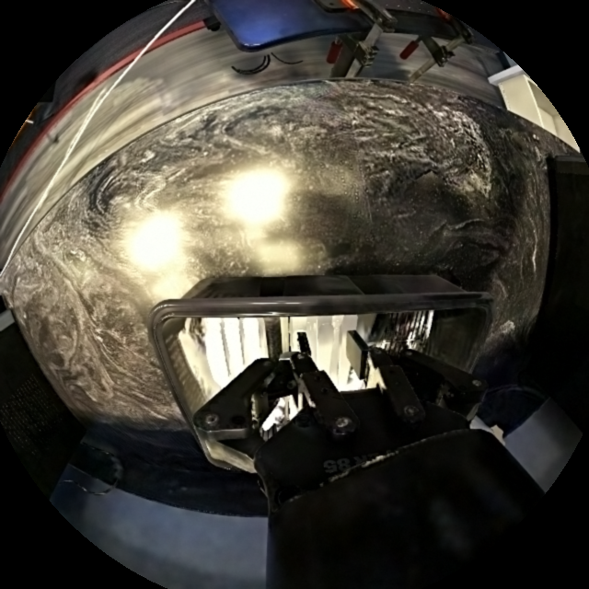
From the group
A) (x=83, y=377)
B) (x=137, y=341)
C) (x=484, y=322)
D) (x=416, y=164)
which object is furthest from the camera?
(x=83, y=377)

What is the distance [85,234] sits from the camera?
0.178 m

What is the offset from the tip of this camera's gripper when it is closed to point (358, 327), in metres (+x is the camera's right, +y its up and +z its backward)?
(0.031, 0.010, -0.017)

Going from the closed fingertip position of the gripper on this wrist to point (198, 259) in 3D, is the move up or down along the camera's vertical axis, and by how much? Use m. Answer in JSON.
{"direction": "up", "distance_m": 0.072}

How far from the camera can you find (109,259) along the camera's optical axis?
0.192 meters

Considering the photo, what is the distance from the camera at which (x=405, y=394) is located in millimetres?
74

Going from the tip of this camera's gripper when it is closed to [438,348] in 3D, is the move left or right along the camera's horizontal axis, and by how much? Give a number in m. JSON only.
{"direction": "right", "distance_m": 0.147}

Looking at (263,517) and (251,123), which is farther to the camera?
(263,517)

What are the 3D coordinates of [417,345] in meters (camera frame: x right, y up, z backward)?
(0.156, -0.065, -0.247)

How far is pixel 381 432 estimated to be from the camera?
6.5 centimetres

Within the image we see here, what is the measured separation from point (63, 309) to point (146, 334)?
0.186 meters

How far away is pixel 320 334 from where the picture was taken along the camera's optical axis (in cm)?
17.7

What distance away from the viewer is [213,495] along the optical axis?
0.309 metres

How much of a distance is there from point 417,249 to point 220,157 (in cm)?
21.6

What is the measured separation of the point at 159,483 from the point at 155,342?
513 millimetres

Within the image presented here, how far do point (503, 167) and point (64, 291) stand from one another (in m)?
0.647

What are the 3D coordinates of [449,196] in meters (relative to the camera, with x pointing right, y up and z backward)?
(0.170, 0.108, -0.184)

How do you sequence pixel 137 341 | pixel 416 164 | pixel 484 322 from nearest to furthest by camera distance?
1. pixel 484 322
2. pixel 416 164
3. pixel 137 341

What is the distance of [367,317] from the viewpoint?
0.165 m

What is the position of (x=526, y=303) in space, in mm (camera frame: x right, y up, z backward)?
(428, -16, -244)

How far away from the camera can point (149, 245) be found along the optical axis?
0.192 metres

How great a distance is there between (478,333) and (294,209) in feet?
0.702

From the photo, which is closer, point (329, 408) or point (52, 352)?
point (329, 408)

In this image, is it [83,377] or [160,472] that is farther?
[160,472]

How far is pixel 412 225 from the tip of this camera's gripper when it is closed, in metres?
0.148

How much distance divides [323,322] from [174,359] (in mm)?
128

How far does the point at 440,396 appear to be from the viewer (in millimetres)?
87
